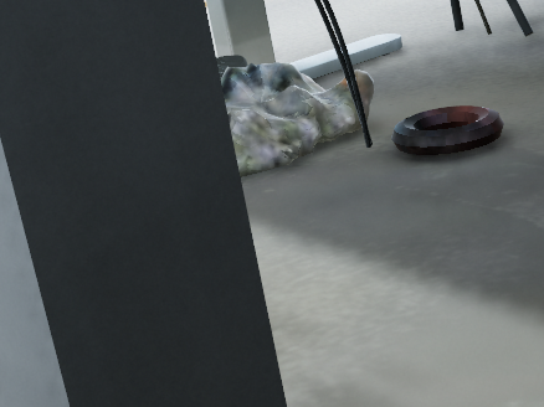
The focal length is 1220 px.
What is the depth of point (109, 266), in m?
0.703
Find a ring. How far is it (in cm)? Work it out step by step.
Pixel: (452, 133)
Edge pixels: (391, 138), (504, 122)
Size in the image = sqrt((504 - 391)**2 + (138 - 122)**2) = 114 px
True size ~ 13.8 cm
Depth = focal length * true size / size in the image = 1220 * 13.8 / 114 = 147.7 cm
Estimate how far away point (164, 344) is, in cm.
73.1
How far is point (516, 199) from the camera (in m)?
1.264
